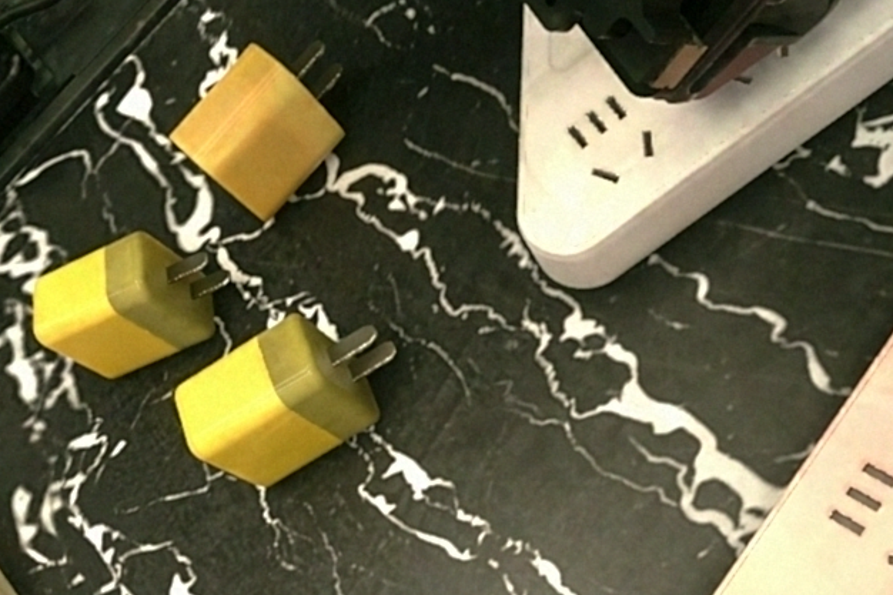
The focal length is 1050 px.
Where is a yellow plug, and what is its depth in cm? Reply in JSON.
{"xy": [89, 311], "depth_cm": 33.7}
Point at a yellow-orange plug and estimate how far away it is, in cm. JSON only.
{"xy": [236, 134], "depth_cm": 33.8}
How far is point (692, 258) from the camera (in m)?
0.298
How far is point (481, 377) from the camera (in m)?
0.314
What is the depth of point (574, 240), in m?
0.279
